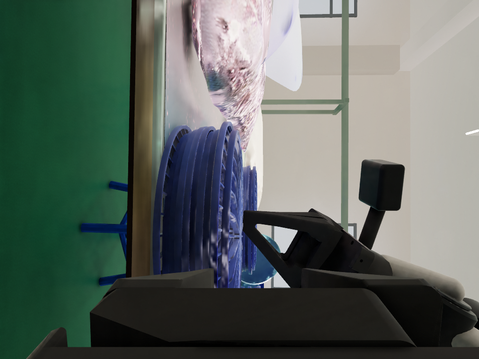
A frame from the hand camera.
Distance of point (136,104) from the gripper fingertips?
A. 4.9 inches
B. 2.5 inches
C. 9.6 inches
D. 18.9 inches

A. 4.9 inches

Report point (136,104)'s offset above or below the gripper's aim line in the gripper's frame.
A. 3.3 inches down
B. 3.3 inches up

B. 3.3 inches up

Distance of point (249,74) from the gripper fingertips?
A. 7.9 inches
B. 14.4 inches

A. 7.9 inches

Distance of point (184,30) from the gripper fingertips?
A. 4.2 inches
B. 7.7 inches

B. 7.7 inches

